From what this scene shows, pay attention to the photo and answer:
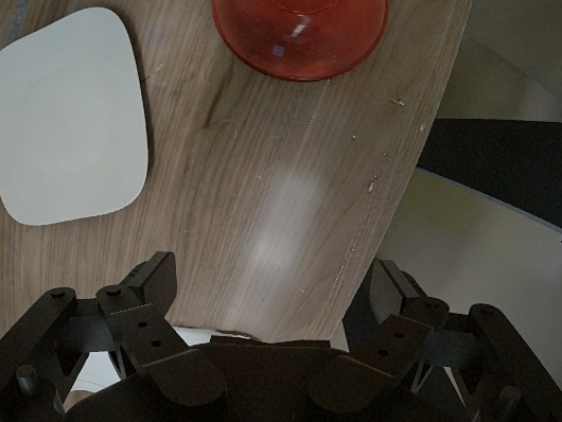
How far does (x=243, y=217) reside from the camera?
337 millimetres

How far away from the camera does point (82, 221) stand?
0.342 meters

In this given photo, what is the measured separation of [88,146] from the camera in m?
0.318

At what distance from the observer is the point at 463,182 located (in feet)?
2.008

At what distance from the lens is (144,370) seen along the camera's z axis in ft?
0.195

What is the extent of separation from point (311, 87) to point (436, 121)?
654mm

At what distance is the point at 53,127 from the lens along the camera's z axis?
31.3 cm

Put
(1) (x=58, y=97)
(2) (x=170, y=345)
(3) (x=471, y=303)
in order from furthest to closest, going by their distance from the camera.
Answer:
(3) (x=471, y=303), (1) (x=58, y=97), (2) (x=170, y=345)

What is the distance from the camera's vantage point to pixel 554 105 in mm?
1093

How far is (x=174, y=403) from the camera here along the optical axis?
0.050 meters

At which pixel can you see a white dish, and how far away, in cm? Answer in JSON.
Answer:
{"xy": [83, 101], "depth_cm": 30.6}

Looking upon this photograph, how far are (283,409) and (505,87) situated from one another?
1.437 metres

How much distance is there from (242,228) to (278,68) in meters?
0.155

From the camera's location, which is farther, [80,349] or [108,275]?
[108,275]

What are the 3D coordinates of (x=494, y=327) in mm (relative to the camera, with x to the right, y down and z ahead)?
(63, 34, 86)

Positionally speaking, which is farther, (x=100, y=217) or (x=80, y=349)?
(x=100, y=217)

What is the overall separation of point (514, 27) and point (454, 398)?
3.435 feet

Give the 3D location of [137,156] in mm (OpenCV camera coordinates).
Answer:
(-135, -52, 306)
